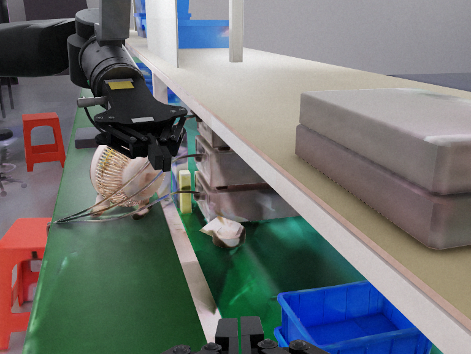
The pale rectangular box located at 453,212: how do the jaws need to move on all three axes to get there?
right by 113 millimeters, then up by 42 millimeters, then forward by 61 millimeters
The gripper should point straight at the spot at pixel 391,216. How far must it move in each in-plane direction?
right by 94 millimeters, then up by 35 millimeters
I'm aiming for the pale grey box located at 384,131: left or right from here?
right
